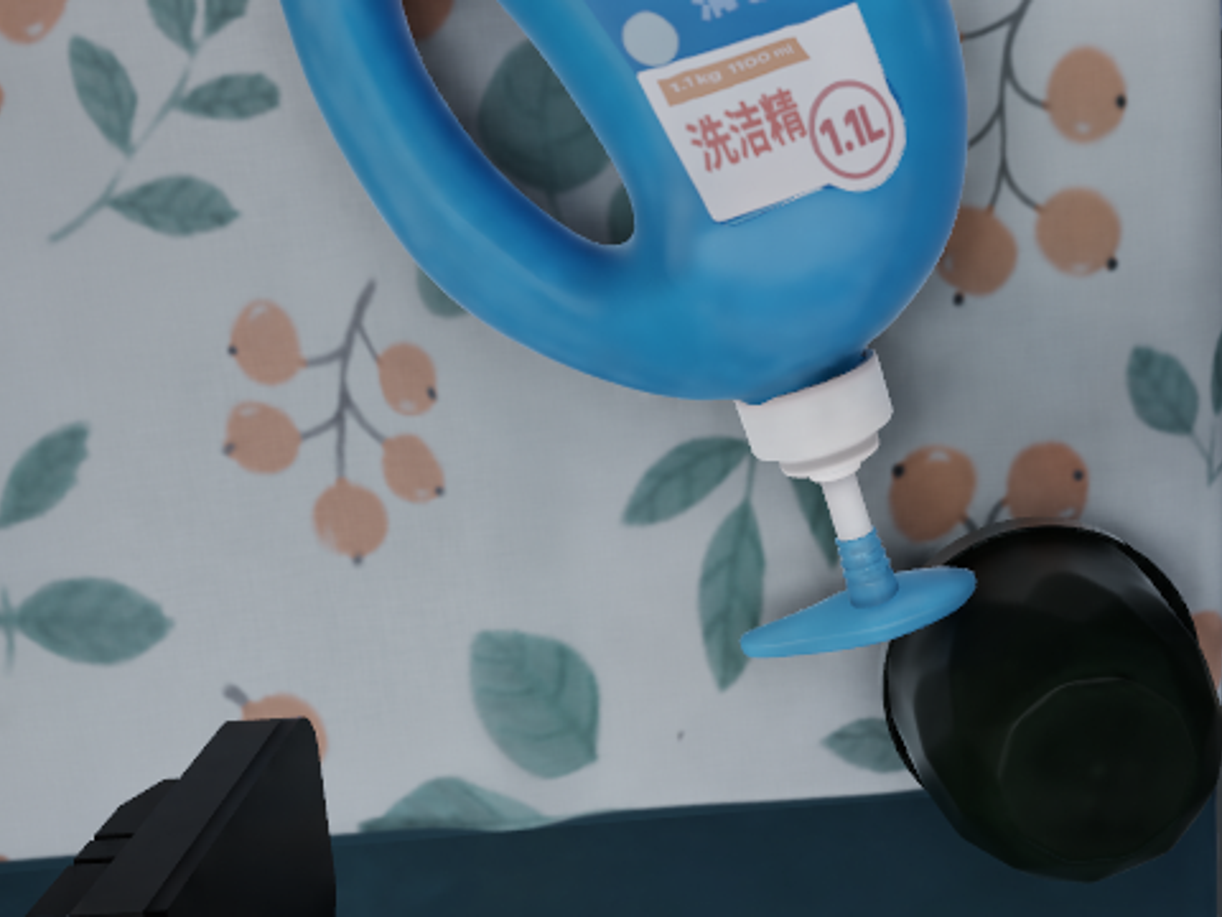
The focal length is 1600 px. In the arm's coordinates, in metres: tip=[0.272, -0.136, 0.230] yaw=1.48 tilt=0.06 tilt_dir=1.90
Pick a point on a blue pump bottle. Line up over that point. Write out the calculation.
Blue pump bottle: pixel (808, 250)
Going straight down, the gripper lands at: (717, 394)
Offset right in the picture ≈ 0.021 m
Offset up in the picture ≈ 0.032 m
Picture right, in the arm's axes = (cos(yaw), sin(yaw)) = (cos(1.48), sin(1.48)) = (0.091, 0.996)
Picture up, in the arm's axes = (-sin(yaw), cos(yaw)) = (-0.996, 0.091)
Move = offset right * picture right + offset up * picture up = 0.021 * (0.091, 0.996) + 0.032 * (-0.996, 0.091) = (-0.030, 0.024) m
Target = tip + move = (0.272, -0.136) + (-0.030, 0.024) = (0.242, -0.112) m
Length of the move = sqrt((-0.030)^2 + 0.024^2) = 0.038 m
Lined up already (within 0.02 m)? 0.038 >= 0.02, so no
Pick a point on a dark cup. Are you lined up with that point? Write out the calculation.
Dark cup: pixel (1093, 706)
Going straight down, the gripper lands at: (717, 394)
Offset right in the picture ≈ 0.079 m
Offset up in the picture ≈ -0.072 m
Picture right, in the arm's axes = (cos(yaw), sin(yaw)) = (cos(1.48), sin(1.48)) = (0.091, 0.996)
Picture up, in the arm's axes = (-sin(yaw), cos(yaw)) = (-0.996, 0.091)
Move = offset right * picture right + offset up * picture up = 0.079 * (0.091, 0.996) + (-0.072) * (-0.996, 0.091) = (0.079, 0.072) m
Target = tip + move = (0.272, -0.136) + (0.079, 0.072) = (0.351, -0.064) m
Length of the move = sqrt(0.079^2 + 0.072^2) = 0.107 m
Lined up (within 0.02 m)? 0.107 >= 0.02, so no
